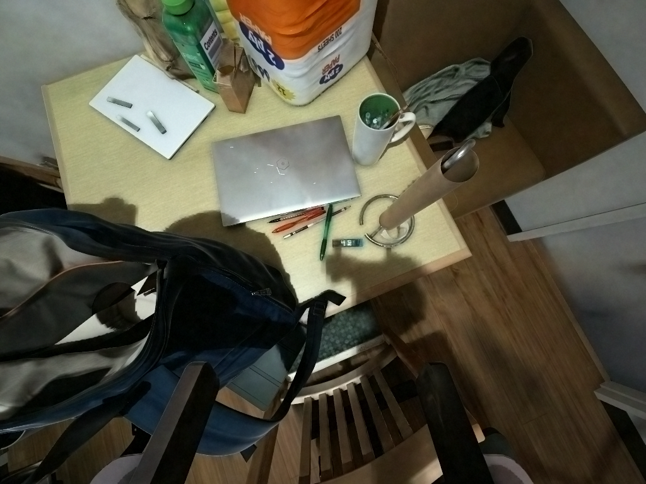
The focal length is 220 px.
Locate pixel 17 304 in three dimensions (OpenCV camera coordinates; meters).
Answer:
(-0.375, 0.076, 0.269)

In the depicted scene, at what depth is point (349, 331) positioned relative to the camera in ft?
2.596

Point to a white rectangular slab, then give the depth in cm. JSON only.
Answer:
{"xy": [157, 116], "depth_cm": 59.3}

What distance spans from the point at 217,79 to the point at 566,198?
139.3cm

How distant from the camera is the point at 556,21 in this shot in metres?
0.741

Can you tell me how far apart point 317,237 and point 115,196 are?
53.7cm

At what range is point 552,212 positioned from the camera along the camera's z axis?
3.363 feet

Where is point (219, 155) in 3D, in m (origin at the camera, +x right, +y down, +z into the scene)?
(-0.263, -0.221, 0.558)

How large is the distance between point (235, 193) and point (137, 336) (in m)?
0.345

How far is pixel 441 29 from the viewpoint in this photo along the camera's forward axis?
749 millimetres

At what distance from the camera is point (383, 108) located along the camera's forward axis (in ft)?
1.523

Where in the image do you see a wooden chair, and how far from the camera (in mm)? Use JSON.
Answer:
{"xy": [354, 321], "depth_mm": 796}

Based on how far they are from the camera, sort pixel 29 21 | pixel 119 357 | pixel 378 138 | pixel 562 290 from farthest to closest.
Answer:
pixel 562 290 > pixel 29 21 > pixel 378 138 > pixel 119 357

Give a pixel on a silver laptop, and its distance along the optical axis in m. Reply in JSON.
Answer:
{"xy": [322, 162], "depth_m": 0.551}

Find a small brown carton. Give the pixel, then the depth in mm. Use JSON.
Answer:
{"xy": [229, 88], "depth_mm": 521}

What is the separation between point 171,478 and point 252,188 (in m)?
0.534

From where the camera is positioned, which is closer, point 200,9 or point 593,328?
point 200,9

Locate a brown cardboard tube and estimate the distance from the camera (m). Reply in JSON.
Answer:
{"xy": [433, 182], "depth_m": 0.277}

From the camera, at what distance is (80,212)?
0.230 meters

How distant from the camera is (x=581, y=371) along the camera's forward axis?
117.9 cm

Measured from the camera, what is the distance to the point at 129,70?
0.619 meters

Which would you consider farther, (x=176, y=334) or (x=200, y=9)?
(x=200, y=9)

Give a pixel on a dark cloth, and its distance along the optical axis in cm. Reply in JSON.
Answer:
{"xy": [469, 107], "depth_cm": 81.1}
